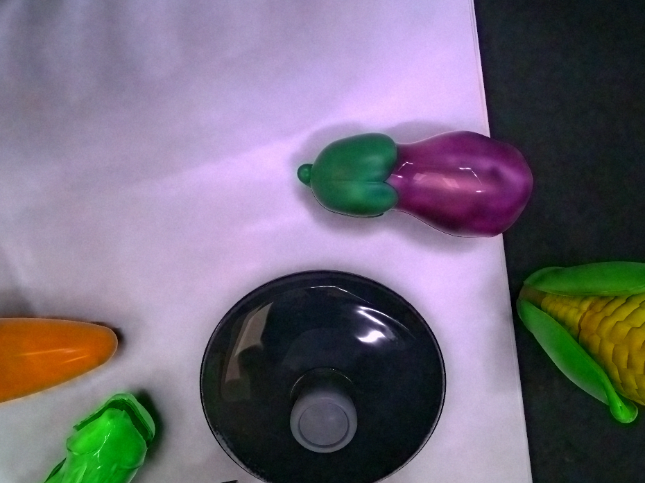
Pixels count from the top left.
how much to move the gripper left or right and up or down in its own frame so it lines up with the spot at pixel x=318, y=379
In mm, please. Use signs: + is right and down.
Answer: [-5, -18]
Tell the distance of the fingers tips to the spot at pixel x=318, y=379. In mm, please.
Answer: 35
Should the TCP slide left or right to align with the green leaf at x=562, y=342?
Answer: right
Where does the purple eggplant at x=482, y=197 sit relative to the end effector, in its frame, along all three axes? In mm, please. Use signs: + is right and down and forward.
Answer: [48, -94, 7]
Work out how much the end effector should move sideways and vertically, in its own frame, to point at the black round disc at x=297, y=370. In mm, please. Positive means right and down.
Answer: [-15, -21]
